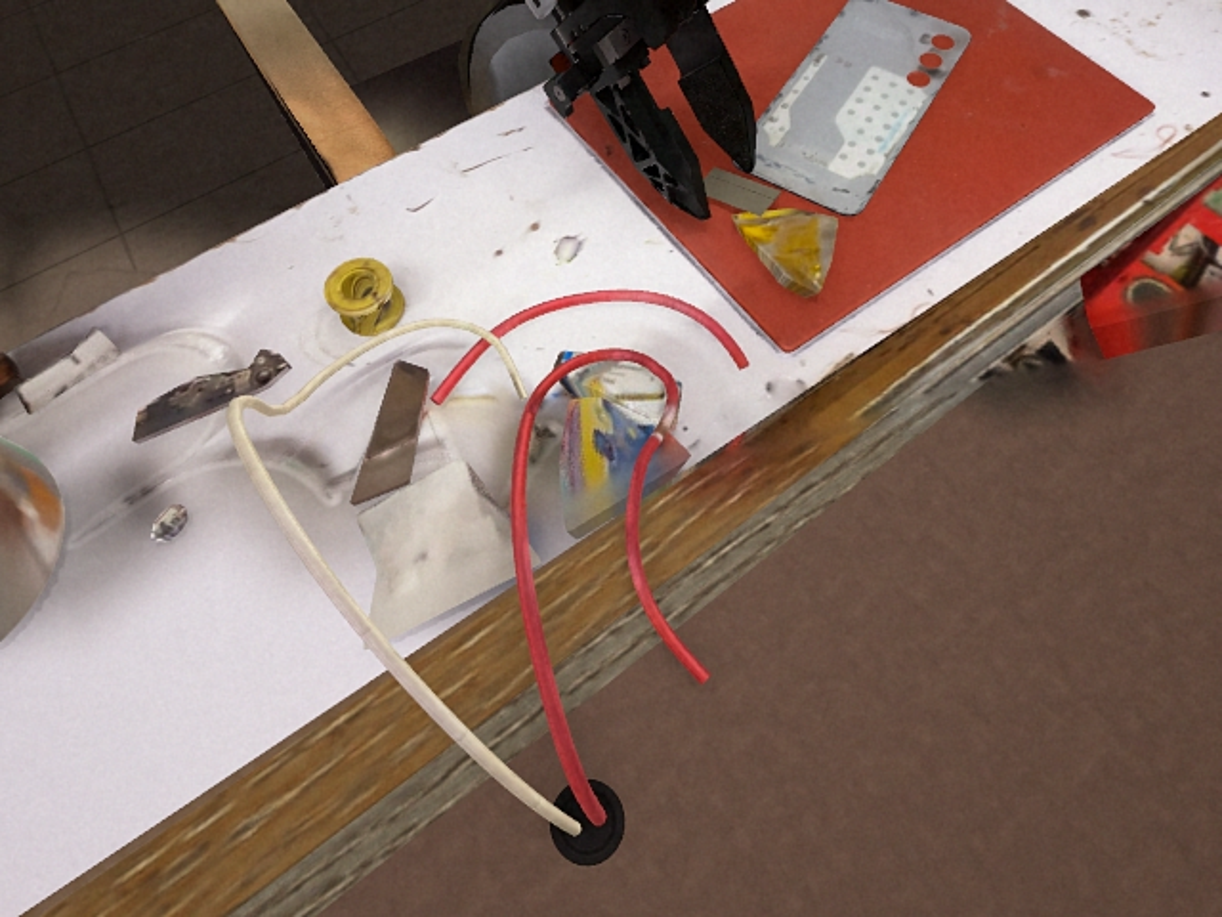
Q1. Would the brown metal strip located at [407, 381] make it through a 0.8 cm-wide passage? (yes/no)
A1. no

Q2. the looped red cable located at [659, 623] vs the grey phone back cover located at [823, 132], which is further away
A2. The grey phone back cover is further away.

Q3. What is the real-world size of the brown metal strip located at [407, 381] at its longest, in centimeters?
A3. around 6.1 cm

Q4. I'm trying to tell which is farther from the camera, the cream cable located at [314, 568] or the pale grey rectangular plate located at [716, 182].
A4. The pale grey rectangular plate is the more distant one.

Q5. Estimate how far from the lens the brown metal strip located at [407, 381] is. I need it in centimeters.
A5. Roughly 27.0 cm from the viewpoint.

